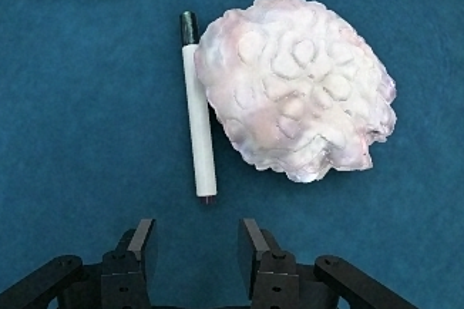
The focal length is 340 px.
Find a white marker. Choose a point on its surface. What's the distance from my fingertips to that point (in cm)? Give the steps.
Where the fingertips would meet: pixel (197, 242), depth ~ 15.5 cm
White marker: pixel (201, 104), depth ~ 22.5 cm
Forward = object depth - fingertip depth = 22.5 - 15.5 = 7.0 cm
Right of the fingertips ~ 0.5 cm
Down from the fingertips ~ -8.4 cm
Total distance = sqrt(forward**2 + right**2 + down**2) = sqrt(7.0**2 + 0.5**2 + (-8.4)**2) = 10.9 cm
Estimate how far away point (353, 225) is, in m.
0.24
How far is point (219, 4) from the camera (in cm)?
23.6
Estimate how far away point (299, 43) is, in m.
0.17
